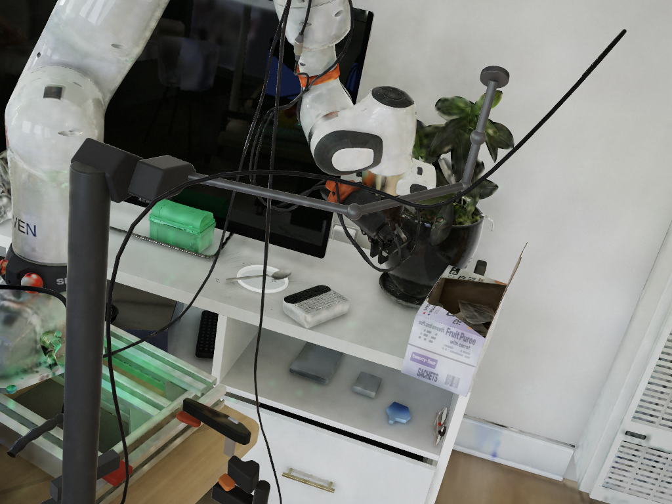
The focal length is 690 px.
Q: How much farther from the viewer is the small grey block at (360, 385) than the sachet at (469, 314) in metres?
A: 0.22 metres.
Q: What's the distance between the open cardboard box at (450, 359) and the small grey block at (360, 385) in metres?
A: 0.37 metres.
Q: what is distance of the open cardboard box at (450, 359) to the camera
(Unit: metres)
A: 1.32 metres.
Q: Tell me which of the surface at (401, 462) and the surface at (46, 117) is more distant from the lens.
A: The surface at (401, 462).
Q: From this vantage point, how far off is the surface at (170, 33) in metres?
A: 1.57 metres.
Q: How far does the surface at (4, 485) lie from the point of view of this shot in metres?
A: 0.83 metres.
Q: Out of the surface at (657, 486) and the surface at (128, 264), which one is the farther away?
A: The surface at (657, 486).
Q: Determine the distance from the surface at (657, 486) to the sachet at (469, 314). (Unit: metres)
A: 0.86 metres.
